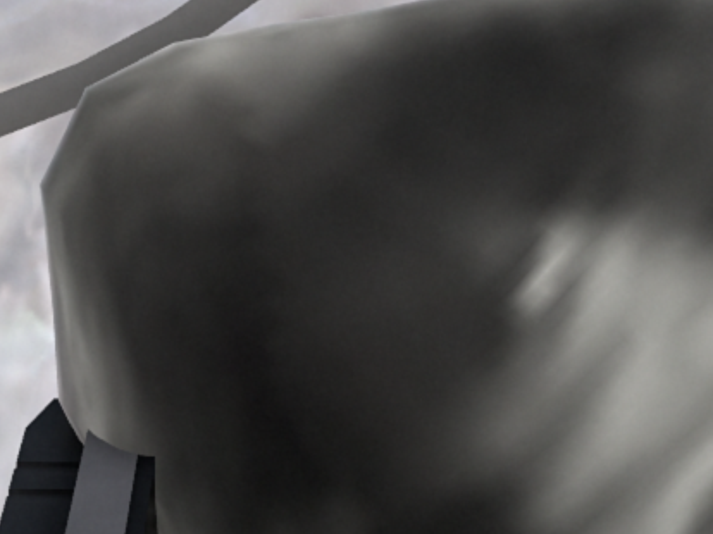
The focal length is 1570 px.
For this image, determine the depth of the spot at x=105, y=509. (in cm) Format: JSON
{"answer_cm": 13.5}
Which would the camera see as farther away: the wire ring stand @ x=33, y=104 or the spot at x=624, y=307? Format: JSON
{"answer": "wire ring stand @ x=33, y=104"}
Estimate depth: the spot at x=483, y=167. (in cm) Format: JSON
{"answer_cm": 13.2}
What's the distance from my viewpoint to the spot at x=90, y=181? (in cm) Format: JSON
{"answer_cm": 13.9}
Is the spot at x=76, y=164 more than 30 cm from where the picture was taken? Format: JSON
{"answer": false}
